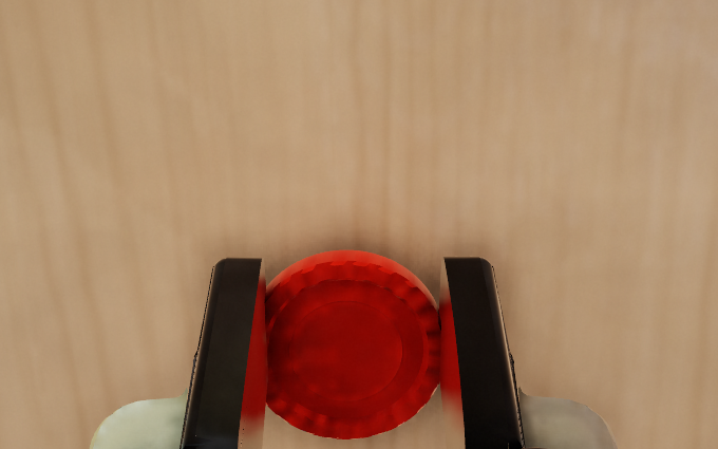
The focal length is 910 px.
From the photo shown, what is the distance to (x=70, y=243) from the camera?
0.160 m

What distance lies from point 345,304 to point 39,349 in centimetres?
6.4

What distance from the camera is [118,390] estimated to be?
171 mm

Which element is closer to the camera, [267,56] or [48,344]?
[267,56]

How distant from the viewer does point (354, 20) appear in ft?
0.473

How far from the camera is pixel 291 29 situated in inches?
5.70

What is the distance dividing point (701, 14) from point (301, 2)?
62 millimetres

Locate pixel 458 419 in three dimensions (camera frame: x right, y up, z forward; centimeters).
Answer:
(1.3, -2.5, 11.8)

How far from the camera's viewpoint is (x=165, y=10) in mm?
144

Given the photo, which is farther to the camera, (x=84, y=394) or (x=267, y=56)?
(x=84, y=394)

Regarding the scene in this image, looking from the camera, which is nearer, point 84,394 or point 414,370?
point 414,370

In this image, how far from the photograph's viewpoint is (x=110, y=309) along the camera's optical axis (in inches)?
6.49

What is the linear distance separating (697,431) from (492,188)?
0.205 ft

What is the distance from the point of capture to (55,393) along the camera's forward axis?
0.172 m

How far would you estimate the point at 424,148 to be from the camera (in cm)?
15.1

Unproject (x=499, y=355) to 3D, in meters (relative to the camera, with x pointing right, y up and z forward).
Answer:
(0.019, -0.017, 0.120)
